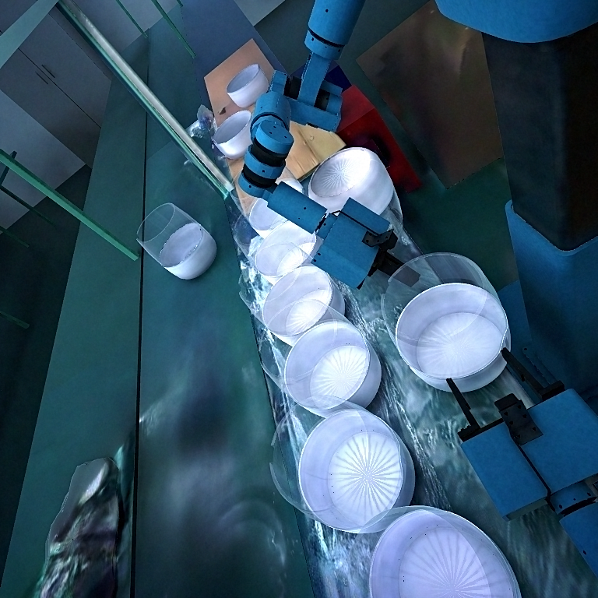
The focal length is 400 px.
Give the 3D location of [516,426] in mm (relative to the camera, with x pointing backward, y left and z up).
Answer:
(-455, -246, -144)

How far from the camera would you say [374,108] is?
1677 millimetres

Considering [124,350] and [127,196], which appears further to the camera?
[127,196]

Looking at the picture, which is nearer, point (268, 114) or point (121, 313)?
point (268, 114)

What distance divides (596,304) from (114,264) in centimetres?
144.2

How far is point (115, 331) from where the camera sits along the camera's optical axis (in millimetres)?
1238

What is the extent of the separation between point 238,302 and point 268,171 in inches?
18.66

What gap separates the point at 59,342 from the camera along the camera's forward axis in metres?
1.386

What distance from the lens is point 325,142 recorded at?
1190mm

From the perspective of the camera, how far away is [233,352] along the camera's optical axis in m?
0.939

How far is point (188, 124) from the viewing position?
1888mm

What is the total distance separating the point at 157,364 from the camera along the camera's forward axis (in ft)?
3.469

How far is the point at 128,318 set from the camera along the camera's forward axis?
123.9 centimetres

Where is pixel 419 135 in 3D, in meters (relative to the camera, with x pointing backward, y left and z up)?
(-2.147, -0.641, 0.874)

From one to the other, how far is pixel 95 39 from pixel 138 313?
714 mm

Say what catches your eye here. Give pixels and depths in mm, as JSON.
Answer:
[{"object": "rounded container", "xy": [437, 298], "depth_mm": 677}]

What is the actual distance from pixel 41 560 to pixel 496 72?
48.39 inches

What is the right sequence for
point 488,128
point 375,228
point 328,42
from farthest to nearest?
point 488,128 > point 328,42 > point 375,228
